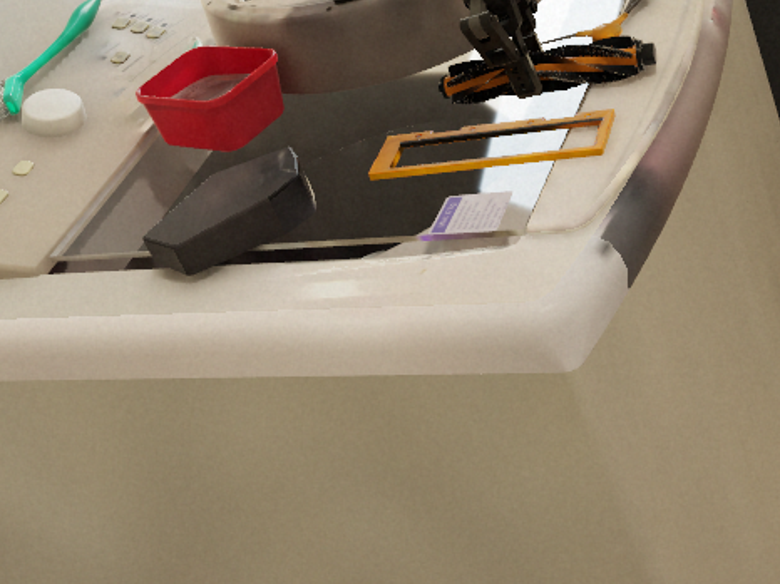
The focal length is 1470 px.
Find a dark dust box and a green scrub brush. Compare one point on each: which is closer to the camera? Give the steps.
Dark dust box: at (266, 188), depth ≈ 116.8 cm
Green scrub brush: at (7, 99), depth ≈ 145.2 cm
Compare the depths: 116.8 < 145.2
Closer to the camera: dark dust box
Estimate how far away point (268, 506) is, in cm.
121.4
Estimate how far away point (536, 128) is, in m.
1.16
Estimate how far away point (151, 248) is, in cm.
119.1
